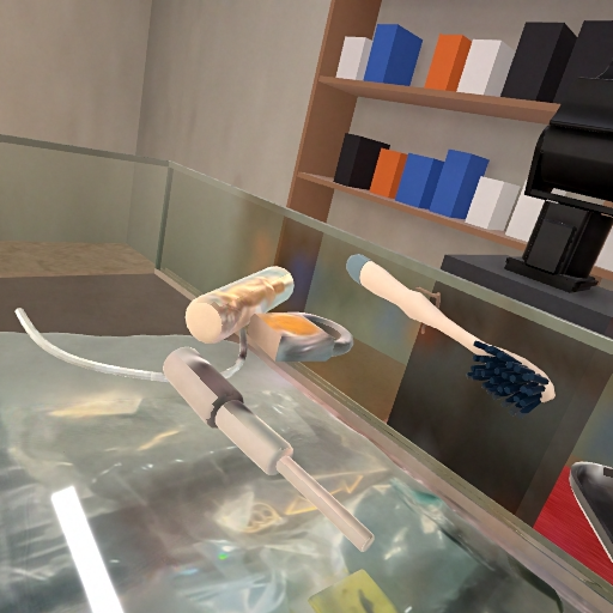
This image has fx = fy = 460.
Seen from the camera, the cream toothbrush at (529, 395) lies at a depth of 14.5 centimeters.
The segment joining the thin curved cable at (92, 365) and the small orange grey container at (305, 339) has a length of 5.8 centimeters.
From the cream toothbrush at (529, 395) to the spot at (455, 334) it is 4.4 centimeters.
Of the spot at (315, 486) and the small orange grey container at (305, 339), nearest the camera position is the spot at (315, 486).
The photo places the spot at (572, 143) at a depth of 36.2 centimeters.
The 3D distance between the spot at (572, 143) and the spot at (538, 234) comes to 7.5 centimeters.
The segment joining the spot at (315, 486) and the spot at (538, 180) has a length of 41.1 centimeters.
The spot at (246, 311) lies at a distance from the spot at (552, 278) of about 33.8 centimeters.
